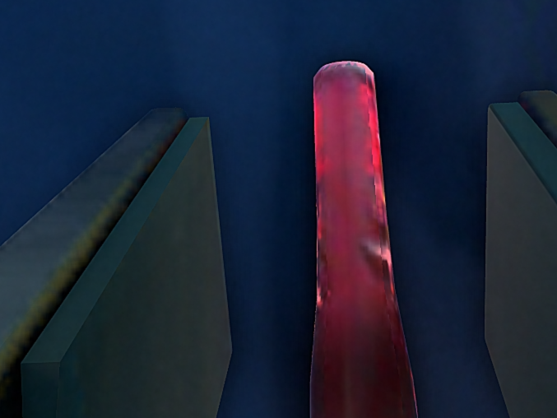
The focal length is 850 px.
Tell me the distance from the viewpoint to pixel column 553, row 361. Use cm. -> 6.2 cm
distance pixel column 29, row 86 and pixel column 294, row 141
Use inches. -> 1.4 in
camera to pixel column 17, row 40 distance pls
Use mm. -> 113 mm
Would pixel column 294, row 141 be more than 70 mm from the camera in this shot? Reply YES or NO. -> YES
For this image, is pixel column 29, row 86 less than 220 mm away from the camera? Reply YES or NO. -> YES
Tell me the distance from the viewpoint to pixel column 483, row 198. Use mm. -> 107 mm
